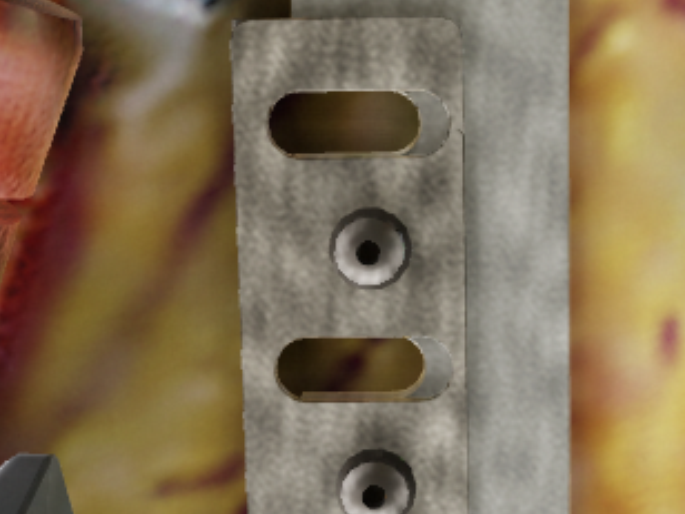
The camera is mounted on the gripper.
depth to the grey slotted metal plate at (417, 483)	6.8 inches
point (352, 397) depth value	6.9 inches
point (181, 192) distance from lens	6.9 inches
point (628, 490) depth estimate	6.9 inches
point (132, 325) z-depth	7.0 inches
